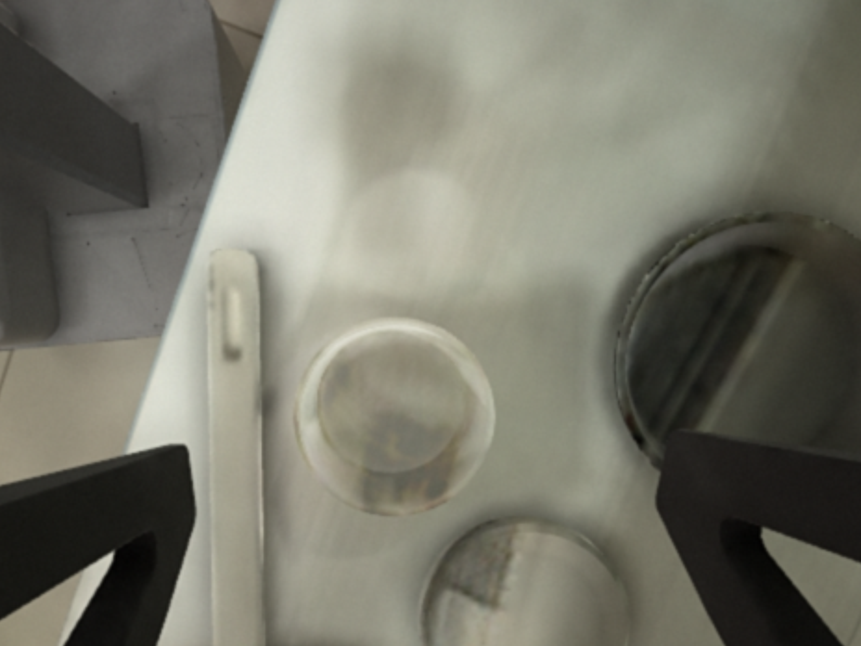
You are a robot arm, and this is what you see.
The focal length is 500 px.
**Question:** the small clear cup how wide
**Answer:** roughly 5.6 cm

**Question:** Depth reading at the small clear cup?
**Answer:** roughly 16.3 cm

